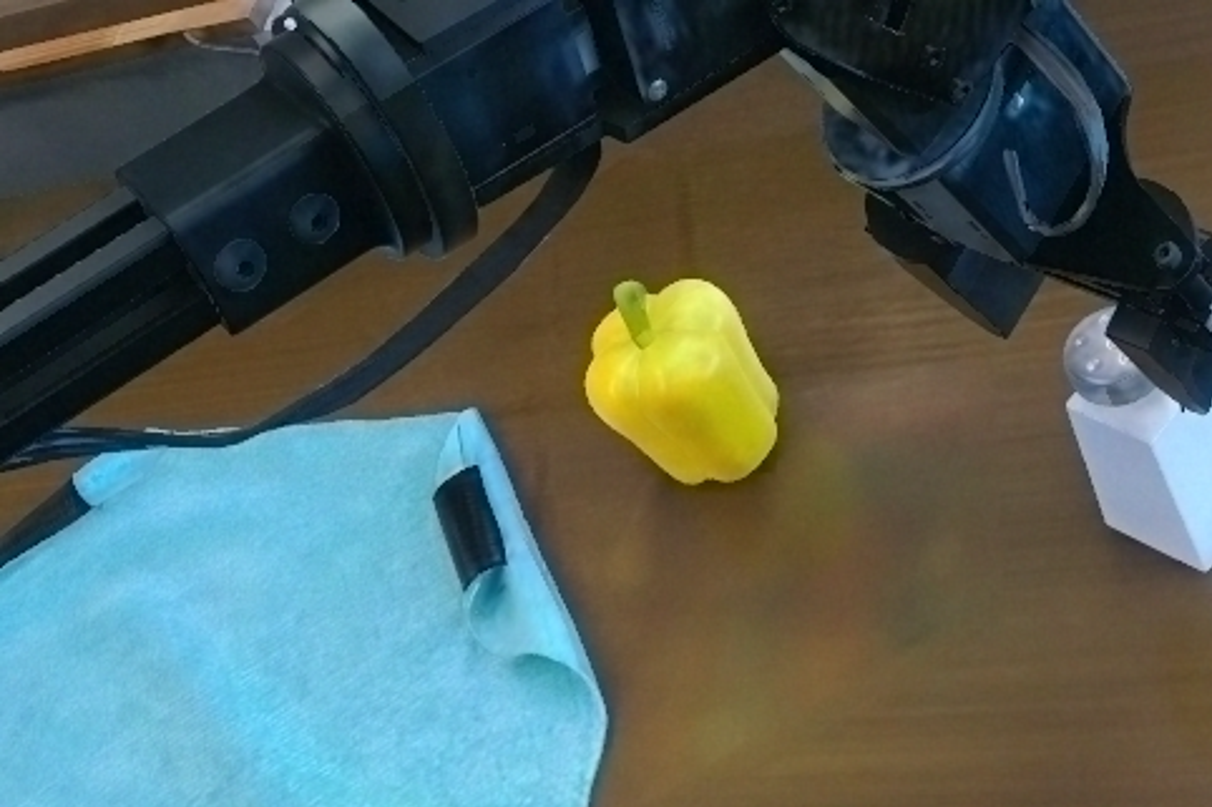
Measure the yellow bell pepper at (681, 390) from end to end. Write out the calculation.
Physical size ≈ 6.1 cm
Edges: (681, 281), (681, 480)
Size in the image = 480 - 281 = 199 px
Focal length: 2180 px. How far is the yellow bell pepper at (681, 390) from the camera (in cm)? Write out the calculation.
Distance from the camera = focal length × physical size / size in the image = 2180 × 6.1 / 199 = 66.8 cm
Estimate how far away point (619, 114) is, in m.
0.38
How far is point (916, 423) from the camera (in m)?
0.64
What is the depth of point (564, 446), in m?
0.69
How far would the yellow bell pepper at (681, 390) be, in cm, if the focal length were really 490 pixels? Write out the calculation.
Distance from the camera = focal length × physical size / size in the image = 490 × 6.1 / 199 = 15.0 cm
